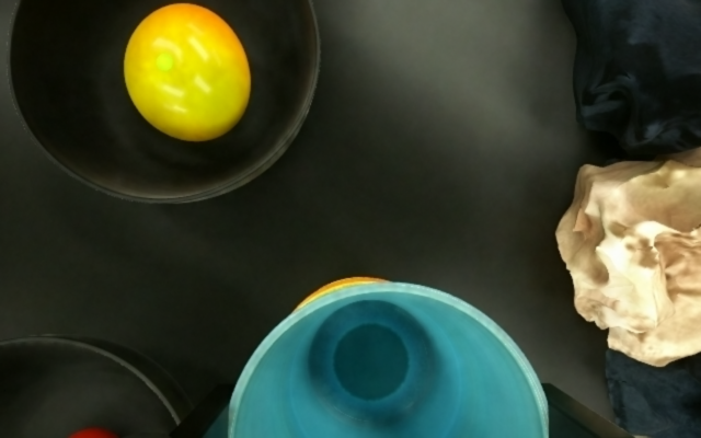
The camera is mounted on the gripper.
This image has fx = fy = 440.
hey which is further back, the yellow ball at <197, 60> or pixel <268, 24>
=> pixel <268, 24>
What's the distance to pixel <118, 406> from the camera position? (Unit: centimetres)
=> 27.8 cm
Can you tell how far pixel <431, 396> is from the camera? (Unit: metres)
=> 0.175 m
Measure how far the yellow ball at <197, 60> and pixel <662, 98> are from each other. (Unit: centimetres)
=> 23.6 cm
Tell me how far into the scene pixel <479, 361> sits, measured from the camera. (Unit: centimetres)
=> 13.2 cm
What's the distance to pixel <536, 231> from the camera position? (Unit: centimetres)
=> 29.8 cm
